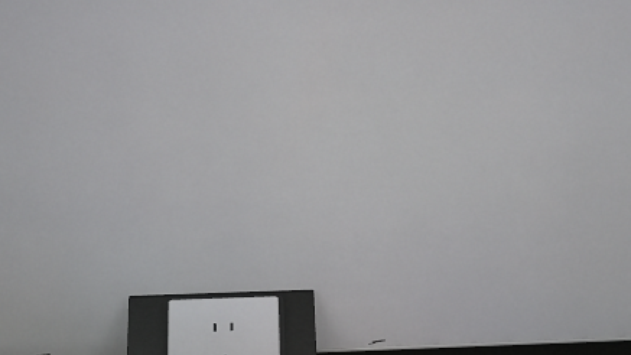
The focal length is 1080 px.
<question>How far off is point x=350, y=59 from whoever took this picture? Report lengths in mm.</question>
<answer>Maybe 744mm.</answer>
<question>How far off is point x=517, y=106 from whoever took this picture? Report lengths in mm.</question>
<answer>Maybe 774mm.</answer>
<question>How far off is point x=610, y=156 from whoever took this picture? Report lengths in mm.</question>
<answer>Maybe 805mm.</answer>
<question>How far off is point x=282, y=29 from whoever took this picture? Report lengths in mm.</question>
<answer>Maybe 728mm.</answer>
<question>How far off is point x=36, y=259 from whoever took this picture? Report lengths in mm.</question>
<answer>Maybe 834mm.</answer>
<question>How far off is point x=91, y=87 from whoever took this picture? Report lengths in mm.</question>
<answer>Maybe 747mm.</answer>
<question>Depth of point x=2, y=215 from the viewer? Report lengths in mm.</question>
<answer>Somewhere near 808mm.</answer>
